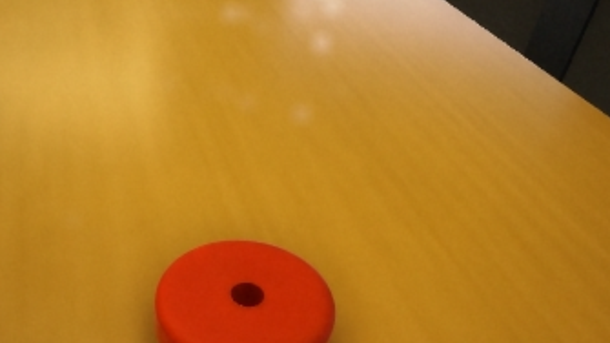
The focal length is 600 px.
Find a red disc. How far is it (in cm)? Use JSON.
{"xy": [201, 305], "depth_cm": 11.8}
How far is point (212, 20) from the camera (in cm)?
26.5
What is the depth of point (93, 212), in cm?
15.3
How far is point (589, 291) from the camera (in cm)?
15.5
